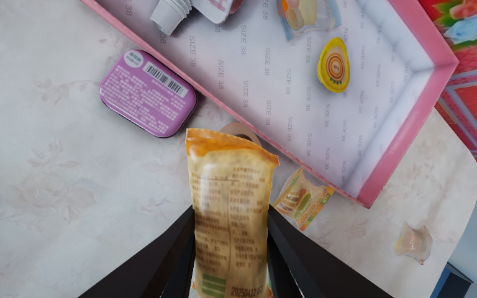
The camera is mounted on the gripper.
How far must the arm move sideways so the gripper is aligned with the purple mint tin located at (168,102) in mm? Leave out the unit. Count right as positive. -44
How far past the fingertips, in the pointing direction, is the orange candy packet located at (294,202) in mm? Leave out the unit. 32
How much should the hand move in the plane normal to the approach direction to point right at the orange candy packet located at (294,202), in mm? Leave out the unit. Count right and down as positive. (56, 26)
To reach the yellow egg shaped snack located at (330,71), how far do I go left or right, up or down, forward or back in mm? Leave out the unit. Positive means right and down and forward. (92, -78, 83)
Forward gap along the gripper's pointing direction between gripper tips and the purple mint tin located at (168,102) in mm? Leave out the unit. 49
